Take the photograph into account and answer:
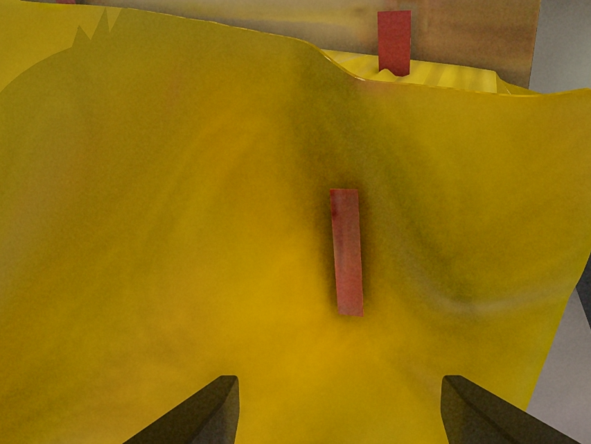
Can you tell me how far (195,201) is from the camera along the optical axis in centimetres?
12.9

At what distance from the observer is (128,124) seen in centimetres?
14.1

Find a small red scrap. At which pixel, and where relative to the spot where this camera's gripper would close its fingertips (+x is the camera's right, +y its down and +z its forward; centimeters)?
(392,39), offset (1.9, -9.7, 2.7)

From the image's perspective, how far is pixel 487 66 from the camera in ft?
0.468

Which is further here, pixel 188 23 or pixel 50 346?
pixel 188 23

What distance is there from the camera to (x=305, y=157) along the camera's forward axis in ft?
0.498

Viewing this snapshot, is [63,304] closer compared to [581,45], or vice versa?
[63,304]

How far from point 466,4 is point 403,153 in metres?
0.066

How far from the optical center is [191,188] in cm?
12.9

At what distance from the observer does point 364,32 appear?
15.2 cm

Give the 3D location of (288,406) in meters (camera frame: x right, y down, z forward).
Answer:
(-0.002, 0.067, 0.153)

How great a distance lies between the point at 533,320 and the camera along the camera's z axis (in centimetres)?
13.3

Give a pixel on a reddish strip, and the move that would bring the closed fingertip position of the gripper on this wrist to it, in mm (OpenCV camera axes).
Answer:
(341, 245), offset (6, -33, 49)

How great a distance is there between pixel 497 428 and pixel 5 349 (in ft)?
0.374

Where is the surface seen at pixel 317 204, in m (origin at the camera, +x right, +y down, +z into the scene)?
(0.009, -0.007, 0.161)

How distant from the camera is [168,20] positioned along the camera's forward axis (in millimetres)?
162

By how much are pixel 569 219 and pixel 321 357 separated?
0.098 metres

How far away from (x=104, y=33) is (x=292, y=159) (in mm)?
91
